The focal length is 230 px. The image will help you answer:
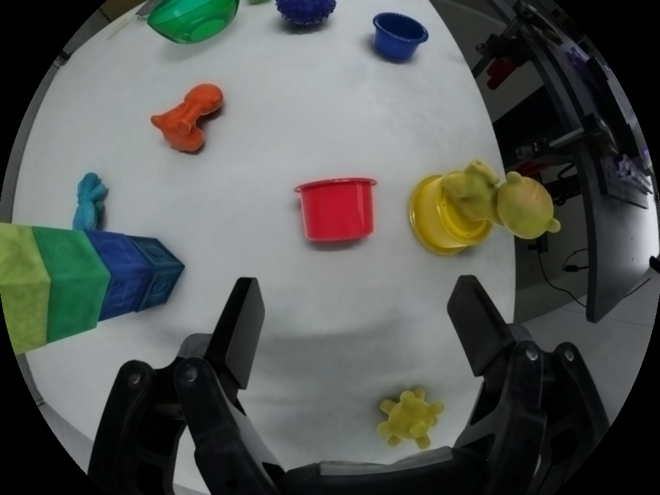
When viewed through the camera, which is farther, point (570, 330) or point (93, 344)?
point (570, 330)

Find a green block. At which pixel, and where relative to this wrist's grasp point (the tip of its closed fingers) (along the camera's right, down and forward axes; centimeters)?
(71, 263), offset (-17.2, -0.2, -2.3)

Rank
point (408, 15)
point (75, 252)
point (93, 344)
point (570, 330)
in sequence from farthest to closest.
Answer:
point (570, 330) > point (408, 15) > point (93, 344) > point (75, 252)

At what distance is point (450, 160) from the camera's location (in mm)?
227

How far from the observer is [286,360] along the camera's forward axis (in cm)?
21.4

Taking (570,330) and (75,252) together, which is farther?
(570,330)

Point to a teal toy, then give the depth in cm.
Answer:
[91,193], 18.2 cm

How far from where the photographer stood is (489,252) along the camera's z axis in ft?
0.74

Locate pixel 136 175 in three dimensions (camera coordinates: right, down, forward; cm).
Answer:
(-24.9, -9.2, 21.1)

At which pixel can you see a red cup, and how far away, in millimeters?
(352, 213), 161 millimeters

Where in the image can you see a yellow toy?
[524,220]

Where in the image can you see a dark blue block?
(161, 274)

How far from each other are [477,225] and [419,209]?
60mm

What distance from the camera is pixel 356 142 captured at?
22.3 cm

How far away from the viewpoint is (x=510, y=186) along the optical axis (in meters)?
0.12

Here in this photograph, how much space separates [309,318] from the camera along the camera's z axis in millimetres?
216

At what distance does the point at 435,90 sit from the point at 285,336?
1.139ft

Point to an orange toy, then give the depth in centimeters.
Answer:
(189, 136), 18.6 centimeters

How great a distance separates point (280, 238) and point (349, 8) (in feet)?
1.30

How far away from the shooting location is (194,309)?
21.1 cm

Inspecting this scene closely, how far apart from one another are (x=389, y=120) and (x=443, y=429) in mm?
404

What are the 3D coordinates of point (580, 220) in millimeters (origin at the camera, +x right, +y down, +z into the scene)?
(1761, -193, 908)

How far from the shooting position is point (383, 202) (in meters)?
0.22
